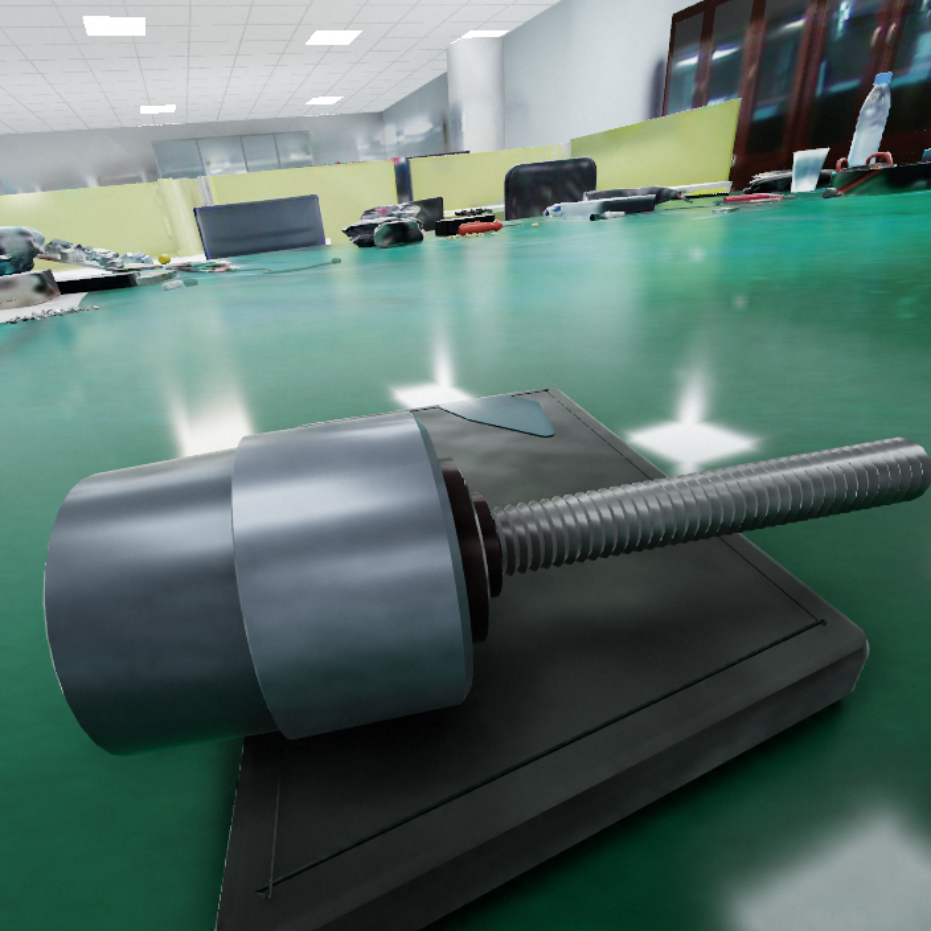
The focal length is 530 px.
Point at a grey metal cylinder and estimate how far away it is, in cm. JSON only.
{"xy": [359, 524], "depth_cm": 4.4}
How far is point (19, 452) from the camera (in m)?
0.185
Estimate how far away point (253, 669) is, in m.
0.044
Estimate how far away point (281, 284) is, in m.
0.596
